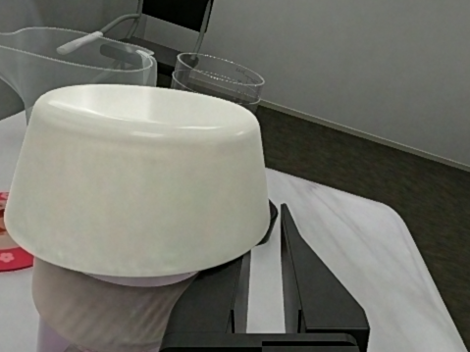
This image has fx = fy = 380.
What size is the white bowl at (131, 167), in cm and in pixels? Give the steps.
True size ≈ 9.5 cm
Edges: (14, 172), (267, 192)
Size in the image = √((267 - 14)² + (192 - 172)²) = 254 px
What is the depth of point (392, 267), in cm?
50.0
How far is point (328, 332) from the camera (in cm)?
11.7
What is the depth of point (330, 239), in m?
0.512
